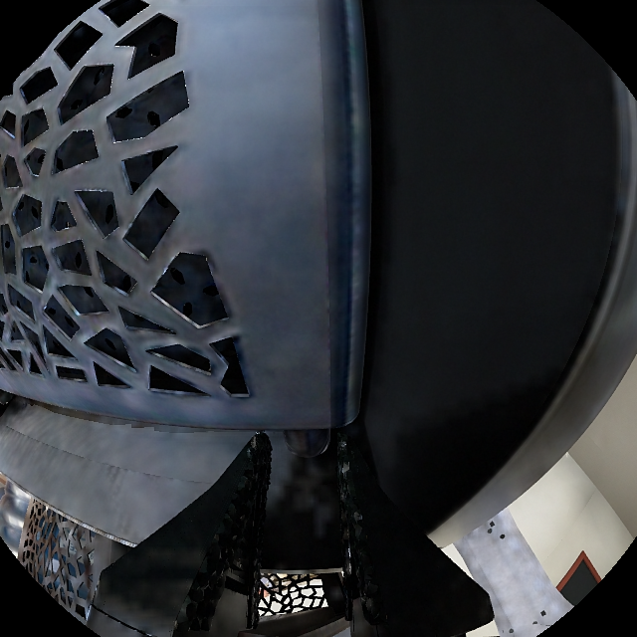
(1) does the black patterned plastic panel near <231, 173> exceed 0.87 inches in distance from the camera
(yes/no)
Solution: yes
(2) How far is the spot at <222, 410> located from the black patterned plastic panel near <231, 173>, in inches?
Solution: Estimated: 2.7 inches.
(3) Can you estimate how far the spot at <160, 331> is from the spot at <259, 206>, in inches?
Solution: I get 1.7 inches.
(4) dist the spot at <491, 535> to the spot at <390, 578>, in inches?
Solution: About 7.9 inches.
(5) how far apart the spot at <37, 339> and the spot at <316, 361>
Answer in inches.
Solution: About 6.4 inches, straight-line.
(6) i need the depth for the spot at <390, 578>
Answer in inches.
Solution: 1.2 inches, roughly.
